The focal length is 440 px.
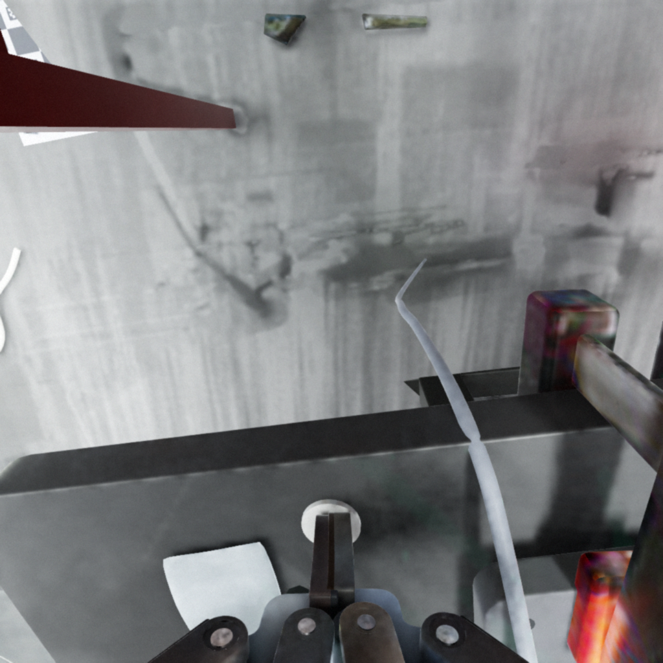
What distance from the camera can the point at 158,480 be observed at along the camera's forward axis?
14.4 centimetres

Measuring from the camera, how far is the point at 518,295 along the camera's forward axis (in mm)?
887

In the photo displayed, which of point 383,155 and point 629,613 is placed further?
point 383,155

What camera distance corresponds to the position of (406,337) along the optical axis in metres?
0.922

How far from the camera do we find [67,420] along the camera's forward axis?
99.6cm

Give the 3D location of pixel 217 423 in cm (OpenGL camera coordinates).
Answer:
(-26.0, -21.0, -100.3)

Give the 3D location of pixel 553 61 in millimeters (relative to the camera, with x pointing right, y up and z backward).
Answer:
(365, 444, -724)

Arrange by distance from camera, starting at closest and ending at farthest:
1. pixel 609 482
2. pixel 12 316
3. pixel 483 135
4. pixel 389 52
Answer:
pixel 609 482
pixel 389 52
pixel 483 135
pixel 12 316

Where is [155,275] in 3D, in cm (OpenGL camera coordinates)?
(-34.5, 11.0, -86.3)

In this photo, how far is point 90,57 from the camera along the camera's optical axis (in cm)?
71.5

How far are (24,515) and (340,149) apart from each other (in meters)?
0.742

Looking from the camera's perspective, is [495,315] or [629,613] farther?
[495,315]

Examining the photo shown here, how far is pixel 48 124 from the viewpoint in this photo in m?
0.223

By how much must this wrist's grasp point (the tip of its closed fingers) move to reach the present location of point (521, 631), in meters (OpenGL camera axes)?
(0.054, -0.017, 0.021)

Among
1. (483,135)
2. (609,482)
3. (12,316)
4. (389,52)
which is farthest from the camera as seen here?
(12,316)

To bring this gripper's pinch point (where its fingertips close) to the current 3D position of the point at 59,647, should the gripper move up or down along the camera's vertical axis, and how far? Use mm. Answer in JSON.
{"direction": "down", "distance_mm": 63}

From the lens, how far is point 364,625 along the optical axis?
0.326 ft

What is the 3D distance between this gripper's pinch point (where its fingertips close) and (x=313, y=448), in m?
0.032

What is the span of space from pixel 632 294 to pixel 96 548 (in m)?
1.017

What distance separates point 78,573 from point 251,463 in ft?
0.284

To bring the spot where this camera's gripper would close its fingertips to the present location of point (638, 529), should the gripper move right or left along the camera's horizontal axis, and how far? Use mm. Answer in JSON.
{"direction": "right", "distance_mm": 103}

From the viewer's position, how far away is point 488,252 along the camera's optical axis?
85.1cm

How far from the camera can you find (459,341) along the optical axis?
3.041ft

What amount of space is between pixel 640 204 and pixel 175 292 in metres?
0.900

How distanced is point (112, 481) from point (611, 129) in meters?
0.927

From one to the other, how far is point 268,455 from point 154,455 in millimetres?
43

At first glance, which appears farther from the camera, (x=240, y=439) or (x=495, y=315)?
(x=495, y=315)
